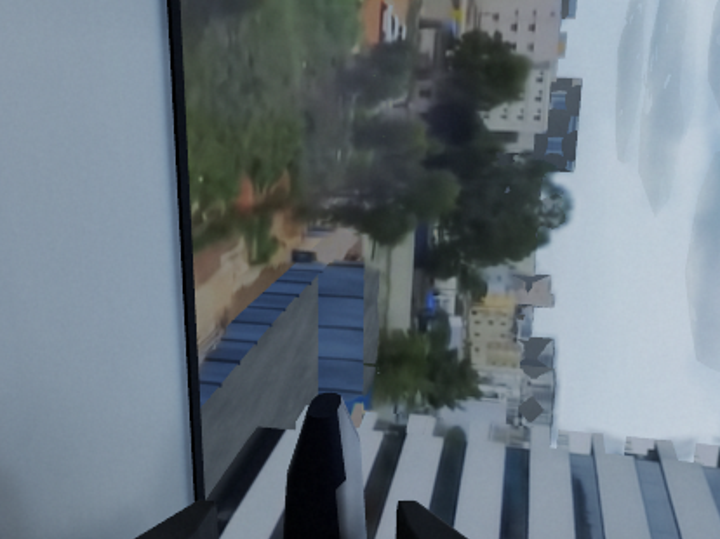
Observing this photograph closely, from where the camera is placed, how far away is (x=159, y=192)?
5.68 inches

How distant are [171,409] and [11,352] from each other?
5.3 centimetres

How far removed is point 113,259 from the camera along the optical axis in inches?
5.10

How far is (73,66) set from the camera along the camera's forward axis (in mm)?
115

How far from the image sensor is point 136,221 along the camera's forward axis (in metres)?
0.136

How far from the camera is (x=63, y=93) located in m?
0.113

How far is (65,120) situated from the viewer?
0.114 metres

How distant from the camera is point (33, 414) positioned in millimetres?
110

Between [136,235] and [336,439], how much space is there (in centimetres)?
4.7

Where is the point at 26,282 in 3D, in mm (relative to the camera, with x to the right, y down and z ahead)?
(-40, 2, 107)

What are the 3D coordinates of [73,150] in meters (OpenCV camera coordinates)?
(-0.037, -0.016, 0.116)

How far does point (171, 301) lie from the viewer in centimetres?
15.2

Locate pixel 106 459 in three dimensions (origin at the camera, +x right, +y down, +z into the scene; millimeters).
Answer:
(-38, 28, 131)

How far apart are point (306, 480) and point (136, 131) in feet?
0.195

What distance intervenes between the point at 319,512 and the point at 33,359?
41 mm

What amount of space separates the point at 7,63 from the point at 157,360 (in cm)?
6.1

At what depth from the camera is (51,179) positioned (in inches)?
4.37
